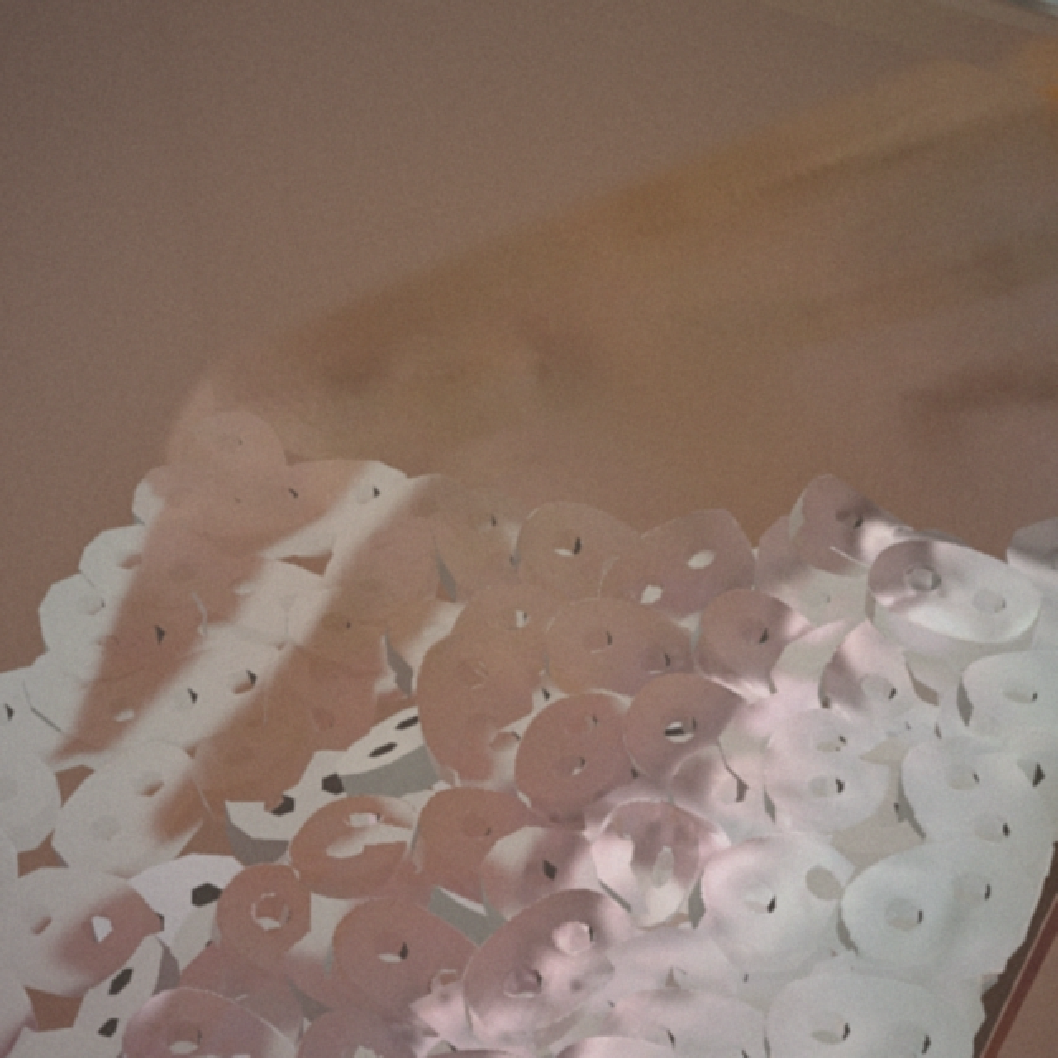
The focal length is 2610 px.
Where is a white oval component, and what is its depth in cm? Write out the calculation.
Pixel: (936, 595)
Edge pixels: (868, 576), (1037, 632)
Size in the image = sqrt((1037 - 868)^2 + (632 - 576)^2) = 178 px
Real size: about 2.2 cm
Depth = focal length * real size / size in the image = 2610 * 2.2 / 178 = 32.3 cm
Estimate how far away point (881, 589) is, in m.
0.33
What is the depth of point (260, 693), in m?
0.36
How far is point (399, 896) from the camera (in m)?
0.32
